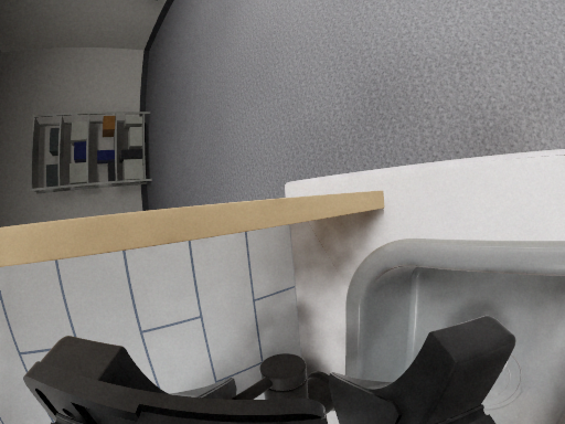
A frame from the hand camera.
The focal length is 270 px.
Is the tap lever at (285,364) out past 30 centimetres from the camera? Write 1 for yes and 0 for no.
0
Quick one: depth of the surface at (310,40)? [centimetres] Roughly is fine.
I'd say 96 centimetres.
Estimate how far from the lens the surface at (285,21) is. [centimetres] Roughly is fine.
106 centimetres.
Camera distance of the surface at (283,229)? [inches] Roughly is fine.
Estimated at 7 inches.
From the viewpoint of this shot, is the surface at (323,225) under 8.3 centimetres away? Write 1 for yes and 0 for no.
0
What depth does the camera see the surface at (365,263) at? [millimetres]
I'd estimate 135 millimetres.
